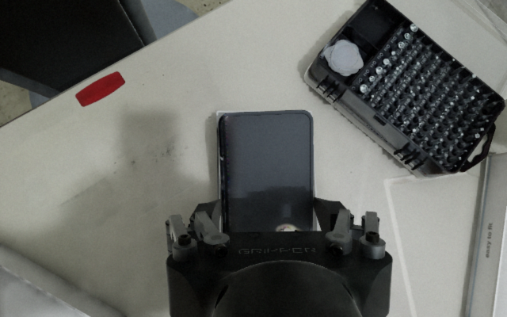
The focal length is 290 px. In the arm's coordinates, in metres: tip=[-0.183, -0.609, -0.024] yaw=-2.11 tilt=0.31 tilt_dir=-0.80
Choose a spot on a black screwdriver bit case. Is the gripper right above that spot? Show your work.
Black screwdriver bit case: pixel (429, 75)
Going straight down, the gripper lands at: (262, 198)
Gap right in the image ≈ 0.154 m
Gap up in the image ≈ 0.109 m
Image right, in the arm's axes = (cos(yaw), sin(yaw)) = (cos(-2.11), sin(-2.11)) = (-0.513, -0.858)
Image up, in the arm's axes = (-sin(yaw), cos(yaw)) = (0.858, -0.513)
Move = gap right × image right + gap up × image up = 0.154 × (-0.513, -0.858) + 0.109 × (0.858, -0.513) = (0.015, -0.188) m
New position = tip + move = (-0.183, -0.609) + (0.015, -0.188) = (-0.168, -0.797) m
Distance to move = √(0.015² + (-0.188)²) = 0.189 m
Lined up (within 0.02 m)? 0.189 ≥ 0.02, so no
